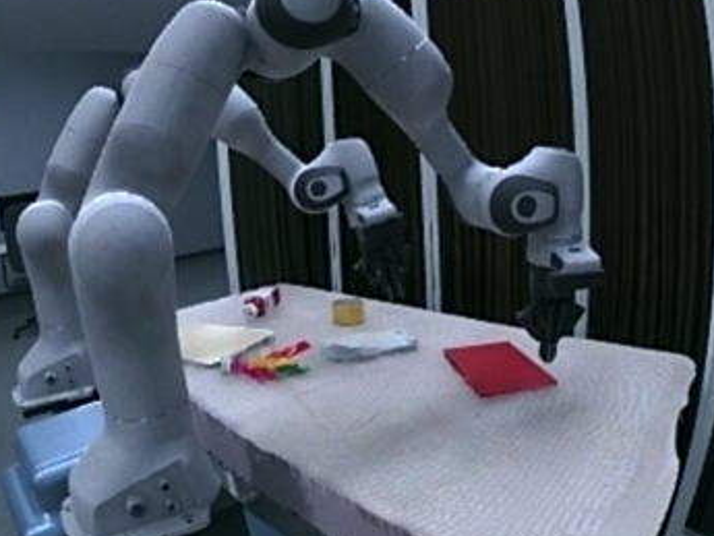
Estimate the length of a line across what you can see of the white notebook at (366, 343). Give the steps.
True span ≈ 20.5 cm
Edges: (322, 349), (411, 337)
Apparent span = √((411 − 322)² + (349 − 337)²) = 90 px
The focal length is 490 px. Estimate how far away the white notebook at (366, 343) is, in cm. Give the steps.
Depth = focal length × true span / apparent span = 490 × 20.5 / 90 = 111.6 cm
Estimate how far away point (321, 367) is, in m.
1.00
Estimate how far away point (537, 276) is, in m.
0.73
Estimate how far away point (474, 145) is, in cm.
146.1
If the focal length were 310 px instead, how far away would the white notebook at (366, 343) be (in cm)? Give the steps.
Depth = focal length × true span / apparent span = 310 × 20.5 / 90 = 70.6 cm
